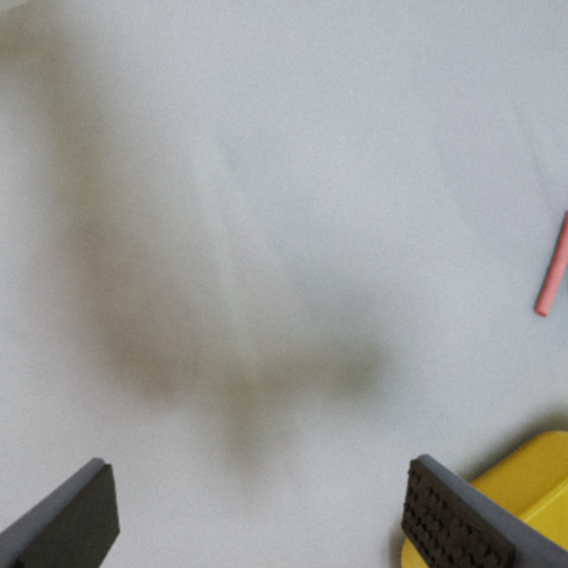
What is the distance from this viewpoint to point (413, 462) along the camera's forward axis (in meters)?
0.095

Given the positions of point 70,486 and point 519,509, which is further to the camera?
point 519,509

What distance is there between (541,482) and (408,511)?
0.118 meters

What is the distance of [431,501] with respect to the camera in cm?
8.1

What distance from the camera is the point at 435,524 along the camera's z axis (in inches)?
2.96

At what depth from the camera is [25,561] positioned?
42mm

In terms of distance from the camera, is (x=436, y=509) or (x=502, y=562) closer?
(x=502, y=562)

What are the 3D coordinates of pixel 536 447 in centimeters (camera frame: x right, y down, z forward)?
(15.4, 10.2, 18.0)

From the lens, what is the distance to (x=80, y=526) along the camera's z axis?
65 mm

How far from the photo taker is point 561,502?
198 millimetres

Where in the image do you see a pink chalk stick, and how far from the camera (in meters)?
(545,301), 0.189 meters

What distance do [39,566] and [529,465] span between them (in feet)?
0.742

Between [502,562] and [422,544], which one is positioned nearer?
[502,562]

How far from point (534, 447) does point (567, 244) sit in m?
0.125

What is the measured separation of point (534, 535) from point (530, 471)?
0.511ft

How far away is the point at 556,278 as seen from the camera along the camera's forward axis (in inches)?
7.43

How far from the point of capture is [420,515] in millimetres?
86

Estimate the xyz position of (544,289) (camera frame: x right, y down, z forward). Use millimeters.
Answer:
(158, 7, 193)
